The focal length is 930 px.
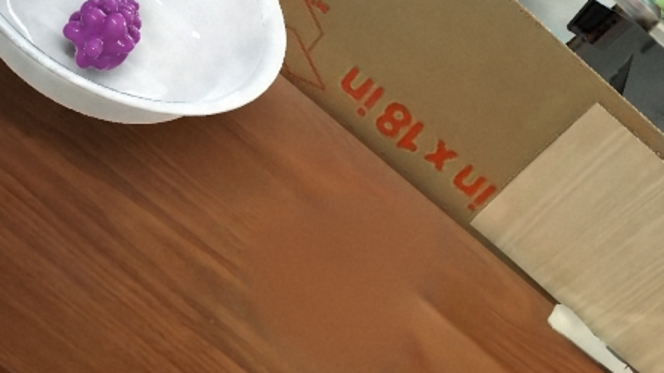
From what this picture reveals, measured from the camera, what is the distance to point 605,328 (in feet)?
2.54

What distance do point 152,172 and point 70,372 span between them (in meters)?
0.15

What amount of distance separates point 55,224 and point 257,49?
0.16 meters

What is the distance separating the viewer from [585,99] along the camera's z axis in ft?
2.31

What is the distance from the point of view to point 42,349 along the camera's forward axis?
0.51 m

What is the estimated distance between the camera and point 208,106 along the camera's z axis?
53.0 centimetres

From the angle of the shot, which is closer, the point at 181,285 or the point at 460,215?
the point at 181,285

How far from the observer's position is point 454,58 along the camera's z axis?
71.6 cm

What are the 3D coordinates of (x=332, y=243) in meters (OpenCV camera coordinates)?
(0.000, 0.041, 0.667)

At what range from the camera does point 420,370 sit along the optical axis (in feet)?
2.12

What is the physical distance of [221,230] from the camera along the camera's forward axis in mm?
618

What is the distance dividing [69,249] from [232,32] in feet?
0.58

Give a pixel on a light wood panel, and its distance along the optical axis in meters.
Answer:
[619, 260], 0.747 meters

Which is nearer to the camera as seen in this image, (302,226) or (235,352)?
(235,352)

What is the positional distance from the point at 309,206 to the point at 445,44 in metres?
0.17

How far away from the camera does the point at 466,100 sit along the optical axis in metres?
0.73

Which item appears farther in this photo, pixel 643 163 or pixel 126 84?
pixel 643 163

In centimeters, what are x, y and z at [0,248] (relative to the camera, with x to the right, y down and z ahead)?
(-18.2, 3.4, 52.5)
